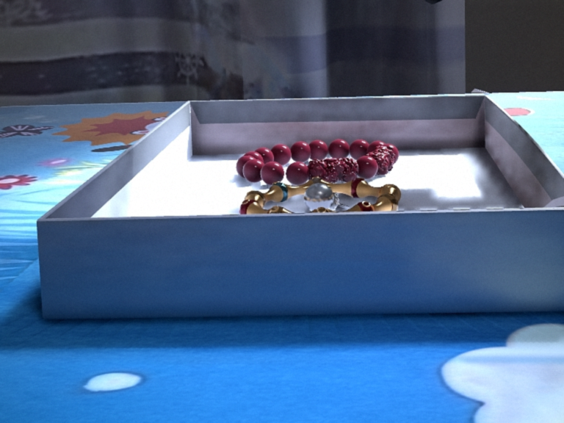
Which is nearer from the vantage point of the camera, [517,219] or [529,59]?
[517,219]

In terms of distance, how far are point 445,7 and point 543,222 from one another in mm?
839

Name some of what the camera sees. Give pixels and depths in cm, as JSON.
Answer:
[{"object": "dark red bead bracelet", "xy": [383, 163], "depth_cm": 56.7}, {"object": "pearl pendant", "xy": [316, 200], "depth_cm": 48.6}]

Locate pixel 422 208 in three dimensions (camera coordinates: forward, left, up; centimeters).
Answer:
(49.3, -6.3, 0.1)

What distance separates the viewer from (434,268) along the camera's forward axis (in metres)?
0.351

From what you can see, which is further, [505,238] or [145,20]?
[145,20]

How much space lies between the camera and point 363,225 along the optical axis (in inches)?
13.80

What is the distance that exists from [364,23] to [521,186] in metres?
0.766

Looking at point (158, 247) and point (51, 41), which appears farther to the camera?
point (51, 41)

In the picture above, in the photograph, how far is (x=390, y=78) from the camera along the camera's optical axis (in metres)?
1.235

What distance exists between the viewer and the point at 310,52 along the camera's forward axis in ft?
3.691

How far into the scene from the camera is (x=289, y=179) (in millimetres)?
550

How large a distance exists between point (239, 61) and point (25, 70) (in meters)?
0.244

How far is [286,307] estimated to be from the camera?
0.358m

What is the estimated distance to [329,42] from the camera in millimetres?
1197

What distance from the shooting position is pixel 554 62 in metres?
1.672

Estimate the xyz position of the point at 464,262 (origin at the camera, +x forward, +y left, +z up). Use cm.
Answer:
(35.0, -5.8, -1.6)
